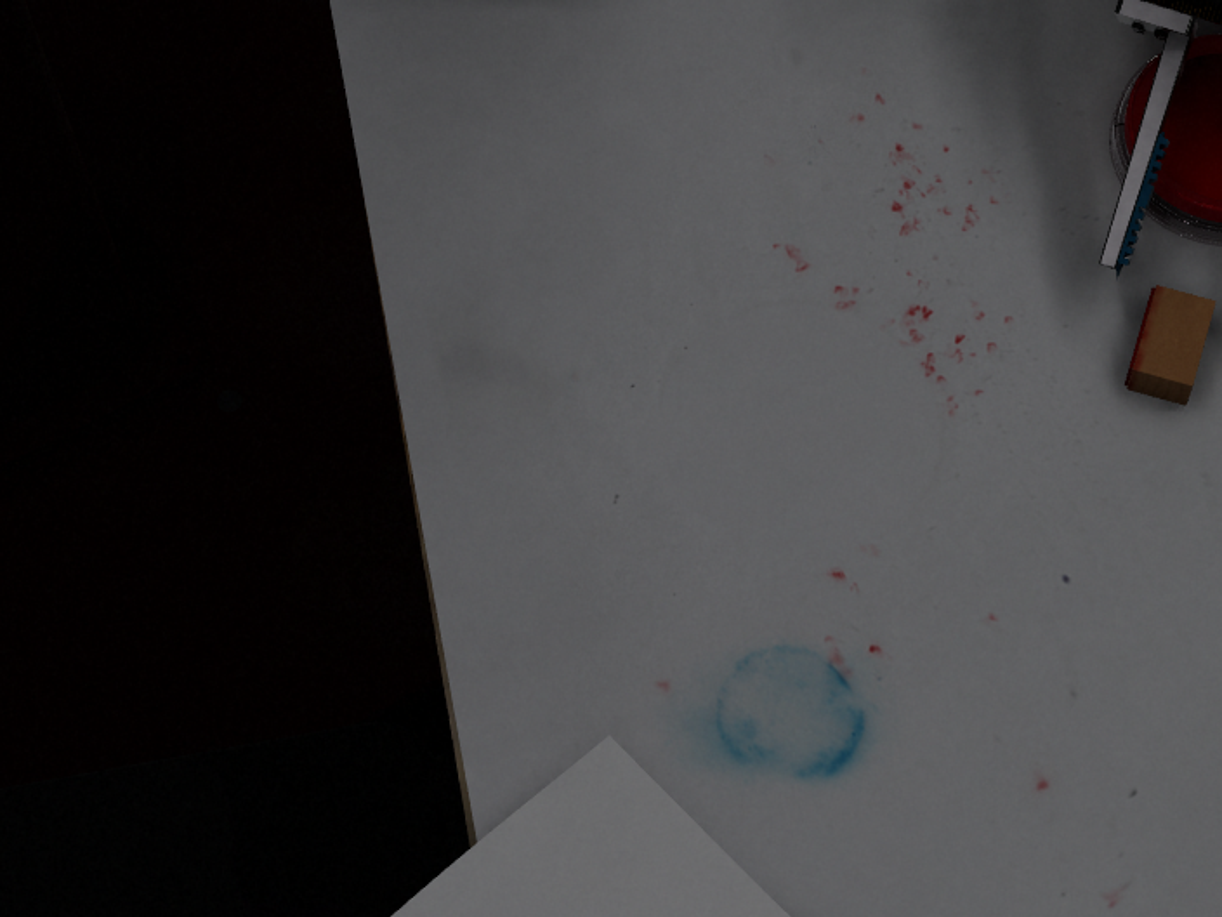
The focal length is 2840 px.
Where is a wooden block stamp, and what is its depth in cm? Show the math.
Location: (1182, 334)
Edges: (1155, 397), (1184, 291)
Span in the image = √((1184 - 1155)² + (397 - 291)²) = 110 px
True span ≈ 3.8 cm
Distance from the camera = focal length · true span / span in the image = 2840 · 3.8 / 110 = 98.1 cm
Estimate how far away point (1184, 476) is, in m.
0.969
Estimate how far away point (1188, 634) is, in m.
0.947
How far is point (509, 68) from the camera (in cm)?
101.9
